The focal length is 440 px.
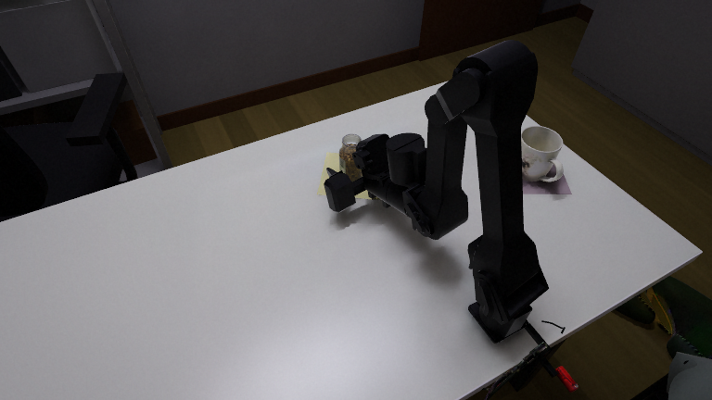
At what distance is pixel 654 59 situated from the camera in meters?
2.010

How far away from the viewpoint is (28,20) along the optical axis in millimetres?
1240

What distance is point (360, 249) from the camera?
0.739 meters

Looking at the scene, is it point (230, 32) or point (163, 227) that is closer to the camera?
point (163, 227)

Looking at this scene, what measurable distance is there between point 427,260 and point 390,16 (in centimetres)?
185.2

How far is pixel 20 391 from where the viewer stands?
0.580 metres

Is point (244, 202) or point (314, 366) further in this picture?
point (244, 202)

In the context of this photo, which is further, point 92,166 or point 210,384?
point 92,166

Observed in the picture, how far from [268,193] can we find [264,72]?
1.470 metres

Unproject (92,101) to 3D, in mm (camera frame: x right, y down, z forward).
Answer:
(-642, -240, 1069)

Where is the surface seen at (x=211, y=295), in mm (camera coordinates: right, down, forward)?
(-223, 148, 678)

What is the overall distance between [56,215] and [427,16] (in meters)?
2.055

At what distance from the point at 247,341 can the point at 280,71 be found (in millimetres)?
1767

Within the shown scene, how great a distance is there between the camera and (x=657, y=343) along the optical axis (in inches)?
54.99

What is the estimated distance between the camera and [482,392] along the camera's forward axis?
129.2 cm

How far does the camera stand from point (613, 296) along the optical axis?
0.684 m

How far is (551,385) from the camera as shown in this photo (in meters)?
1.307

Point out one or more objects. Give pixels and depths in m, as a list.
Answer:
- white mug (538, 144): 0.859 m
